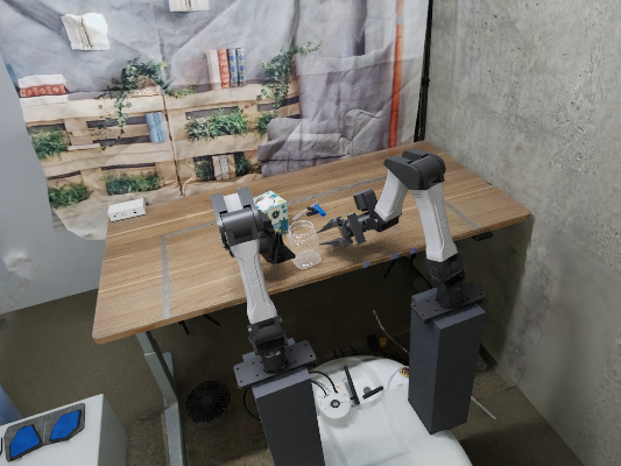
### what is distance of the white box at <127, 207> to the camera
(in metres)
The depth is 1.76 meters.

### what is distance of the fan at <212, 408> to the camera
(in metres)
The camera is 1.95 meters from the fan at <212, 408>.

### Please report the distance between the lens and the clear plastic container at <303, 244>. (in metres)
The clear plastic container at <303, 244> sits about 1.34 meters away.

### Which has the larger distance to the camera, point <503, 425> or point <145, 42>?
Looks like point <503, 425>.

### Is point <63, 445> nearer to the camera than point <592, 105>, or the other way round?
Pretty sure it's point <592, 105>.

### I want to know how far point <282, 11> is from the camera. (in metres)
Estimated at 1.60 meters.

